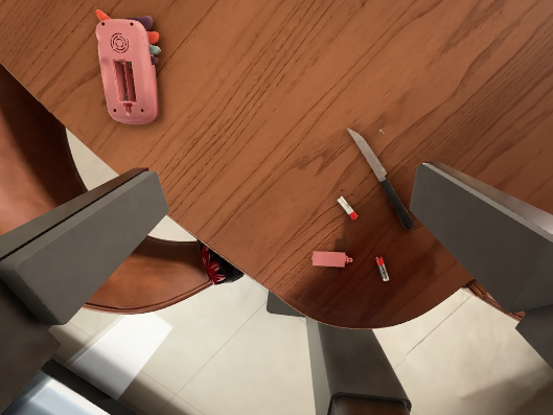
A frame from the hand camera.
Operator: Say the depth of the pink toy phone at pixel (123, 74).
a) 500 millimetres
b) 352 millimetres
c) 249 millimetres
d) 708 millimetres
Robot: b
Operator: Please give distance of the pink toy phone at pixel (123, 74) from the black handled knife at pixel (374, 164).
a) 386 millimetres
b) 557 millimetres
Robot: a
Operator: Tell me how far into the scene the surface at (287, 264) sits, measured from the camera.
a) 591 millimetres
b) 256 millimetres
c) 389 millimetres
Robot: c
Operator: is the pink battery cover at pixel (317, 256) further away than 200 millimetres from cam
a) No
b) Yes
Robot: b
